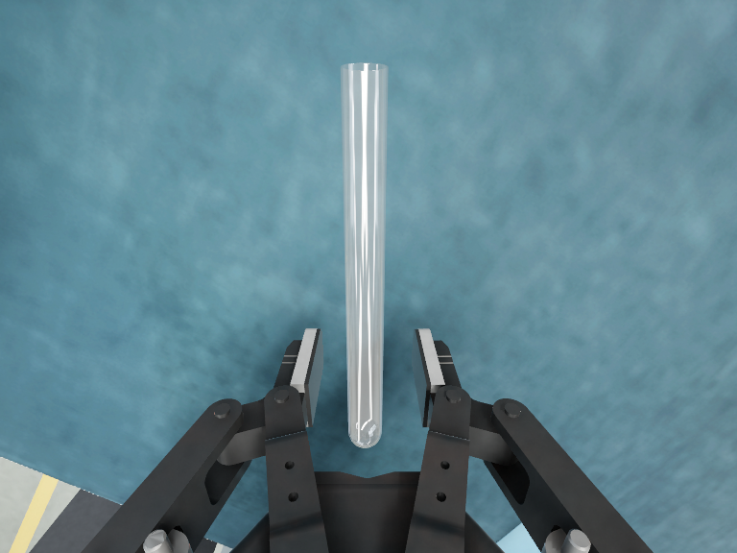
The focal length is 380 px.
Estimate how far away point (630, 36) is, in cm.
16.1
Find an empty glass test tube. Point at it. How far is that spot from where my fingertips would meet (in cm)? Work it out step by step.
Where the fingertips would meet: pixel (367, 352), depth ≈ 16.9 cm
Empty glass test tube: pixel (366, 402), depth ≈ 20.4 cm
Ahead = object depth − fingertip depth = 20.4 − 16.9 = 3.5 cm
Right of the fingertips ≈ -0.1 cm
Down from the fingertips ≈ 3.5 cm
Straight-line distance = √(ahead² + right² + down²) = √(3.5² + (-0.1)² + 3.5²) = 5.0 cm
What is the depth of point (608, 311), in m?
0.21
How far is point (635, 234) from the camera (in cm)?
19.2
